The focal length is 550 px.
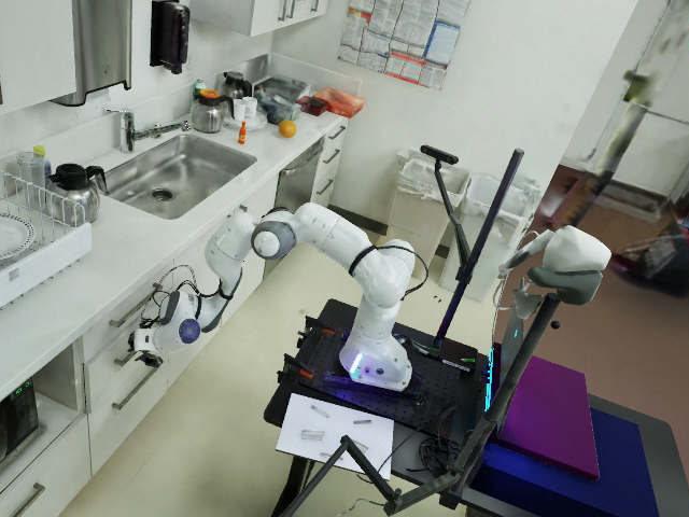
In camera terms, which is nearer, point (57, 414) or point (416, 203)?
point (57, 414)

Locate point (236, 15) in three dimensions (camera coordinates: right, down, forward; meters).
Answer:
(-0.488, -1.093, 2.459)

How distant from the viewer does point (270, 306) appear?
301.3 cm

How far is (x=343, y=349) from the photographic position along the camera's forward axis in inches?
64.52

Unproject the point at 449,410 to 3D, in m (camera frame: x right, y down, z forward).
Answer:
(0.278, 0.405, 1.471)

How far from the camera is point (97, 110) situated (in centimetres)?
218.0

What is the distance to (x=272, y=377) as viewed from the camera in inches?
102.19

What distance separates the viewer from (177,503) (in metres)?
1.994

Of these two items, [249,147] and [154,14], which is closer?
[154,14]

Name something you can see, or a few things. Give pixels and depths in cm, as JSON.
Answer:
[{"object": "dish rack", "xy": [15, 277], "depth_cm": 142.5}]

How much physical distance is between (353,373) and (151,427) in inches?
43.04

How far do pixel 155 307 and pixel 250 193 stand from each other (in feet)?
2.214

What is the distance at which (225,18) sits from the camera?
2482mm

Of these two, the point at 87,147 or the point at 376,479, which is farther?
the point at 87,147

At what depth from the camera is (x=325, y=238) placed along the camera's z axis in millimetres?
1427

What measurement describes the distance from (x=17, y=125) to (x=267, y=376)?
1.469m

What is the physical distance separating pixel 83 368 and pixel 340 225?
945 mm

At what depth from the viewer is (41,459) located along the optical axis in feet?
5.197
